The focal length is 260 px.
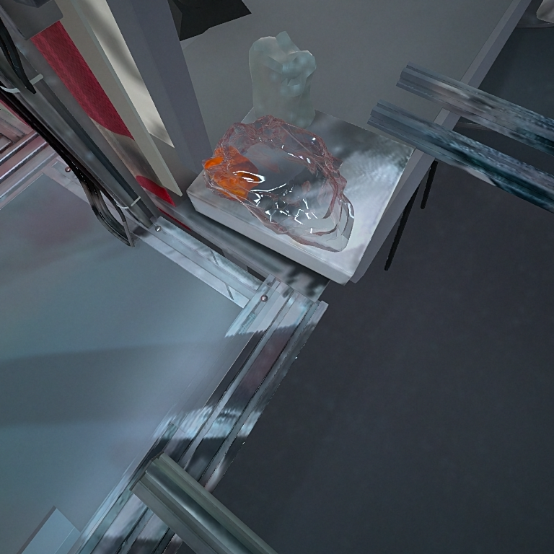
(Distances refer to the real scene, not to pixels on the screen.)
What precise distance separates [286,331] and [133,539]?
10.40 inches

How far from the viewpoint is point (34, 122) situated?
0.701 ft

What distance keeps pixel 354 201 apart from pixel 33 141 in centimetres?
53.4

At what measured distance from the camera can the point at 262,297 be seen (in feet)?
1.09

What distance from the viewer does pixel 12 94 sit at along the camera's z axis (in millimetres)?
195

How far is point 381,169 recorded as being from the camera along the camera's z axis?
0.35 metres

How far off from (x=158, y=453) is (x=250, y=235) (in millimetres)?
278

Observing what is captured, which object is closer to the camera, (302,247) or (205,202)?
(302,247)

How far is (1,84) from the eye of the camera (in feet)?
0.61

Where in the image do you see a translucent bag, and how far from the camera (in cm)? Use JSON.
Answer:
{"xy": [276, 63], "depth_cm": 28.9}

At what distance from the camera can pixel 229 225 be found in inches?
14.24

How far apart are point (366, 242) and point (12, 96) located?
1.127ft

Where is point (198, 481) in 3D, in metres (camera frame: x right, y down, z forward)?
(-0.084, 0.219, 0.274)

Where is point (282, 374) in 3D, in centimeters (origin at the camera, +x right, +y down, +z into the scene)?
(0.7, 11.7, 30.9)

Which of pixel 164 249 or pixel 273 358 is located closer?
pixel 273 358

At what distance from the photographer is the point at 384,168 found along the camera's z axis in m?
0.35

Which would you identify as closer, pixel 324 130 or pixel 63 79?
pixel 63 79

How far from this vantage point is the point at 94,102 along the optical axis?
0.806ft
